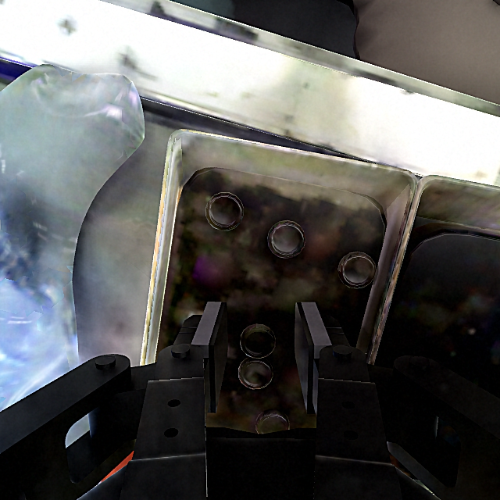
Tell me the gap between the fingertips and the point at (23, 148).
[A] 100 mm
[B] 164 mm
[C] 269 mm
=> [B]
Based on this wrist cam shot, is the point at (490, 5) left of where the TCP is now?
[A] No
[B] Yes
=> [A]
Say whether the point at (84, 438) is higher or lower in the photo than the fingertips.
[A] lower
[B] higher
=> [A]
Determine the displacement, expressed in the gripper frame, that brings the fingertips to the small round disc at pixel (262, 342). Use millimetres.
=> Right 0 mm / down 9 mm / forward 12 mm.
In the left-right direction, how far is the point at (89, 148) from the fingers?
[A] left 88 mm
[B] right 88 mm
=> [A]
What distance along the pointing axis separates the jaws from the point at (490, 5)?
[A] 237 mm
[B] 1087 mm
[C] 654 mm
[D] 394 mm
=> [A]
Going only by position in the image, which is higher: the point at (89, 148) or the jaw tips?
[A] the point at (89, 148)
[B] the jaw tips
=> [A]
